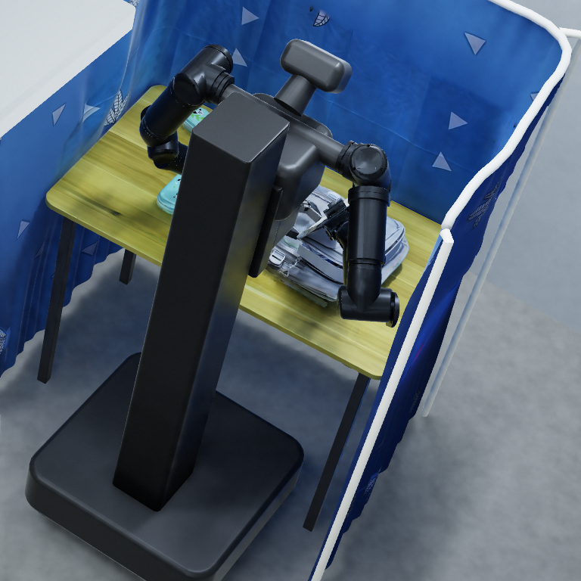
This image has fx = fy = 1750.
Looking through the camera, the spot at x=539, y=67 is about 14.0 feet away.
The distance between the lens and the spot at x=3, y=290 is 15.1 feet.
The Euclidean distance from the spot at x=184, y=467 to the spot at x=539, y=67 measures 4.5 feet.
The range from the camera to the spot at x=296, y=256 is 14.7 feet.
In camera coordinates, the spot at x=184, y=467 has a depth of 14.8 feet.
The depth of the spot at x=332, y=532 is 14.3 feet.
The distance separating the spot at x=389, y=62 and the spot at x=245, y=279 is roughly 2.6 feet.
